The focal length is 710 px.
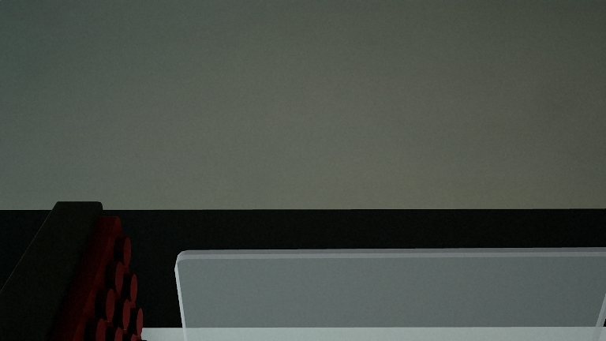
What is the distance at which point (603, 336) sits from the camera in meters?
0.091

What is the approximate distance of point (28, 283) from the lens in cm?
6.4

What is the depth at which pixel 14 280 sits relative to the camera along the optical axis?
0.064 meters

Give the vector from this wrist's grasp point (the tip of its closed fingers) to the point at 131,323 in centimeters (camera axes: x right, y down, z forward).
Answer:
(-3.0, 0.5, -0.5)

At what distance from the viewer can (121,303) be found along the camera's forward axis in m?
0.072

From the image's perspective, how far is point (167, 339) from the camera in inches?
3.57

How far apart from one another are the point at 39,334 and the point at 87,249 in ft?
0.040

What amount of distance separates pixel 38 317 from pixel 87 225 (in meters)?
0.013

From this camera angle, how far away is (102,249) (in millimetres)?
69

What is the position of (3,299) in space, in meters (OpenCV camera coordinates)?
(-0.026, 0.011, 0.062)

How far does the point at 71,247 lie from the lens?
68 millimetres

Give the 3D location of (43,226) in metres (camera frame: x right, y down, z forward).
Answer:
(-0.026, 0.006, 0.071)

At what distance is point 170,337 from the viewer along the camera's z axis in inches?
3.56

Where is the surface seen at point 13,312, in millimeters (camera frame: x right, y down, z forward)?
(-25, 12, 61)

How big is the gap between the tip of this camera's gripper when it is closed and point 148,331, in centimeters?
3.3

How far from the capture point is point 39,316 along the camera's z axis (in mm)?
60
